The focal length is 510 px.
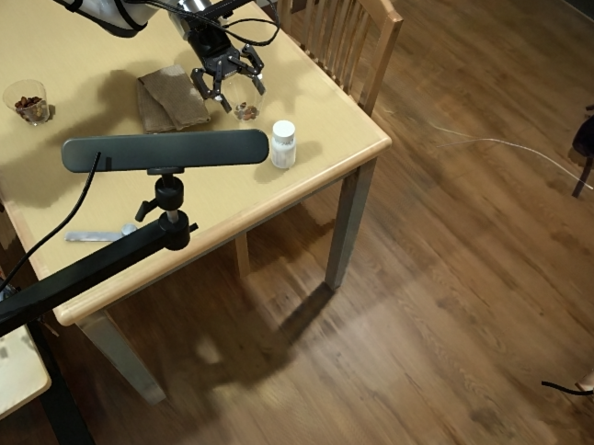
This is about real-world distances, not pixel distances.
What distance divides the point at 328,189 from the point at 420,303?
56.0 cm

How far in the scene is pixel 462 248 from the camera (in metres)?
1.885

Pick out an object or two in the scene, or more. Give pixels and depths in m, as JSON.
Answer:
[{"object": "clear cup", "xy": [247, 85], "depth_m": 1.063}, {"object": "towel", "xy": [159, 98], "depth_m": 1.136}, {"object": "white pill bottle", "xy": [279, 152], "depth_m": 1.035}, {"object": "grey measuring scoop", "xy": [83, 237], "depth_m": 0.972}]

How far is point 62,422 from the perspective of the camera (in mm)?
1439

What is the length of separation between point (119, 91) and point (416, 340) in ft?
3.861

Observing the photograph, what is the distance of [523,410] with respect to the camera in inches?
62.49

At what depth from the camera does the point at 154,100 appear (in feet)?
3.791

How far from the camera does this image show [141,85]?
3.874 ft

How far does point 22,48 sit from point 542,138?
1954 mm

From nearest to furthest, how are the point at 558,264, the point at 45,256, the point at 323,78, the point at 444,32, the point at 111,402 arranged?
the point at 45,256, the point at 323,78, the point at 111,402, the point at 558,264, the point at 444,32

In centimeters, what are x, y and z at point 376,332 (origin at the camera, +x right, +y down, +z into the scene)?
(26.4, 36.4, 170.5)

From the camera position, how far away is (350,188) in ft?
4.210

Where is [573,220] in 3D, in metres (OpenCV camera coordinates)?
(1.059, -0.009, 1.968)

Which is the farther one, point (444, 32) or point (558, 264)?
point (444, 32)

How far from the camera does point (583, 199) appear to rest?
202.3 centimetres

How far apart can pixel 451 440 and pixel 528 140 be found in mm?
1298

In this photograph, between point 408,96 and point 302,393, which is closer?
point 302,393

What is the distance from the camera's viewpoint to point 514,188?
6.688ft
